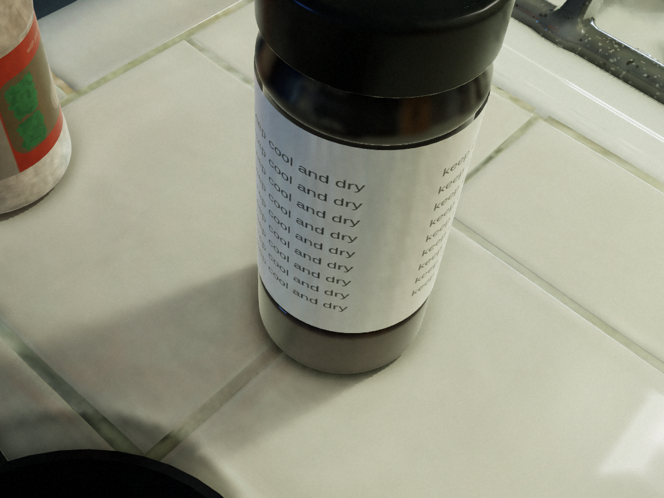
At what distance from the camera does the burner grate at (560, 26) appear? (Unit: inches) approximately 11.7 inches
Need depth of the point at (165, 277) from the camera. (Unit: inches) approximately 8.5 inches
Let me know the depth of the point at (631, 212). (Unit: inches) approximately 9.5 inches
Distance of the point at (50, 432) from the lens? (Unit: inches) approximately 7.4 inches
For this image, is the camera closer to the point at (104, 117) or not, when compared with the point at (70, 319)? (yes/no) no
How much distance separates the camera from the point at (112, 224)? (Unit: inches) approximately 8.9 inches
depth from camera for the point at (659, 173)
(Unit: inches) approximately 10.1 inches
